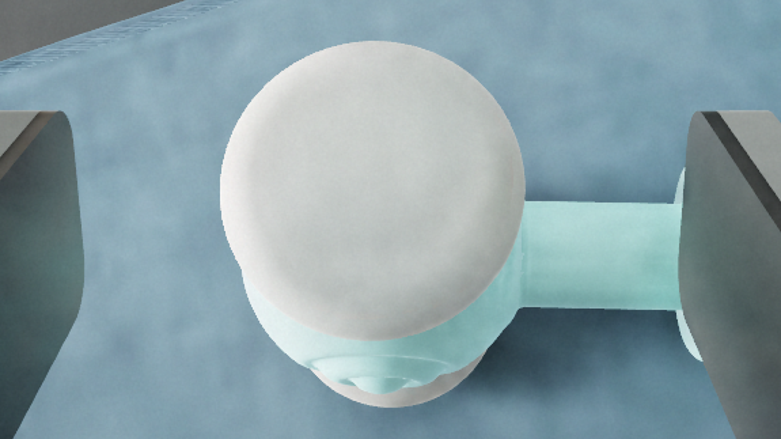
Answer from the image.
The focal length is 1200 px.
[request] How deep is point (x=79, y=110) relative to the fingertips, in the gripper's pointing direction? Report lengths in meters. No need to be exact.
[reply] 0.11
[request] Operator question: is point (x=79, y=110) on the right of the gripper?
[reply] Nope.
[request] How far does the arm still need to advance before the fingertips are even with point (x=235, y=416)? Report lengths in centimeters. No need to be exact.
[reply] 7
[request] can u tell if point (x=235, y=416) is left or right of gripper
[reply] left
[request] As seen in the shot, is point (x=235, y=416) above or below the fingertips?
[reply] Below.
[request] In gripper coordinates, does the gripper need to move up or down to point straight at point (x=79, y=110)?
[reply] down
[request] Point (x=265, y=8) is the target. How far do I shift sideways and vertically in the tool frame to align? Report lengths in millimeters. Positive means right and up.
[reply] -24, -11
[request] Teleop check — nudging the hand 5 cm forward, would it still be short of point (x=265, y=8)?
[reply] Yep.
